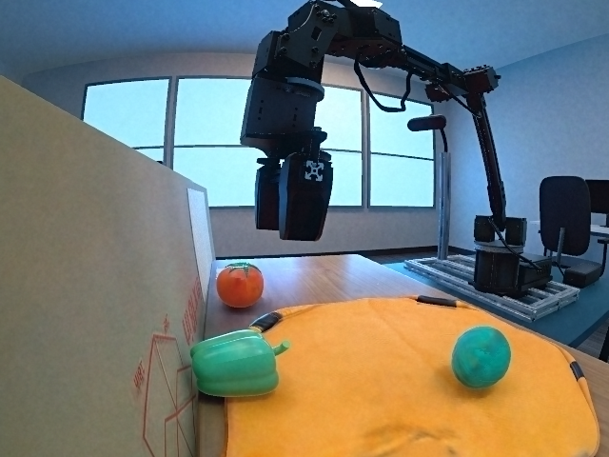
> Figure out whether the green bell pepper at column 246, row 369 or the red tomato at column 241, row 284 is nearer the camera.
The green bell pepper
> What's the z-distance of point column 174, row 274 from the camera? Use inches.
8.0 in
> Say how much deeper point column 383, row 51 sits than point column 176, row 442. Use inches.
4.5 in
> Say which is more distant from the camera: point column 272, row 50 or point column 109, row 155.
Point column 272, row 50
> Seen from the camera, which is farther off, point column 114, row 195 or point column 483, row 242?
Point column 483, row 242
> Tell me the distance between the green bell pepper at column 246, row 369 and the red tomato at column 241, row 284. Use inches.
6.7 in
